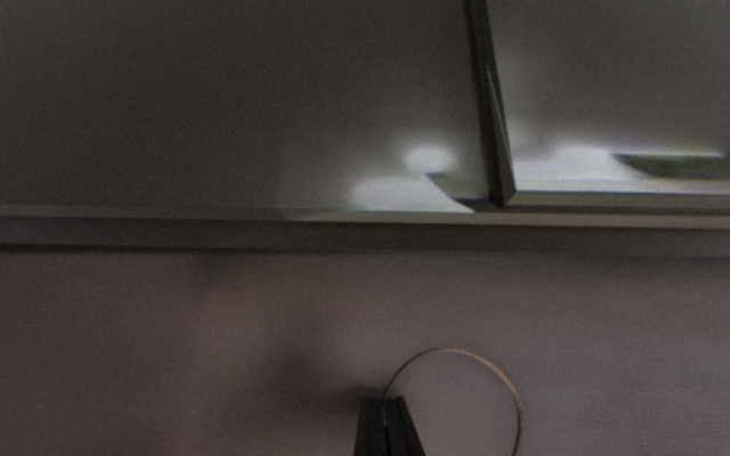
distance camera pixel x=407, y=417 Answer: 126mm.
distance pixel x=397, y=444 and pixel x=509, y=384 Answer: 79mm.
Let me check the distance from pixel x=398, y=446 to the thin curved cord located at x=509, y=383. Answer: 78mm.
